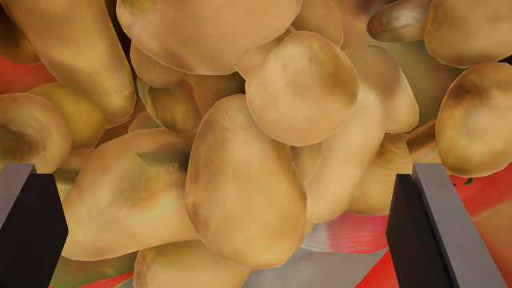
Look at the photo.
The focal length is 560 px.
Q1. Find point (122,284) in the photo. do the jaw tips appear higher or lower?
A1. The jaw tips are higher in the photo.

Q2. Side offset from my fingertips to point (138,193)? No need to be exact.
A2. Around 1 inch to the left.

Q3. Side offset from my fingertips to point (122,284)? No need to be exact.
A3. Around 2 inches to the left.

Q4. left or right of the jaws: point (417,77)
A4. Confirmed: right.

